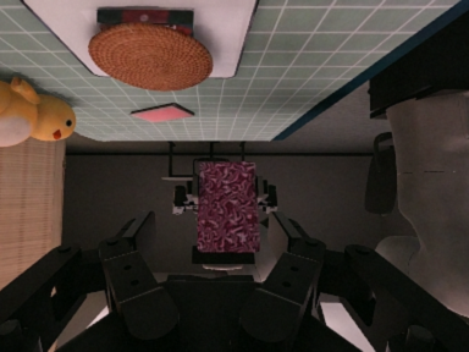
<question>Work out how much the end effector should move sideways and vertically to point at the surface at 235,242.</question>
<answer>Right 2.1 cm / down 4.2 cm.</answer>
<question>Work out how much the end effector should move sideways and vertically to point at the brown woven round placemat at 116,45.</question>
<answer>Left 10.4 cm / up 14.3 cm.</answer>
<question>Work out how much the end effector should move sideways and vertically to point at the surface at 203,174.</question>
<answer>Left 0.8 cm / up 1.4 cm.</answer>
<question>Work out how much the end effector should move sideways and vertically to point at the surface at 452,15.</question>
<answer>Right 24.7 cm / up 17.0 cm.</answer>
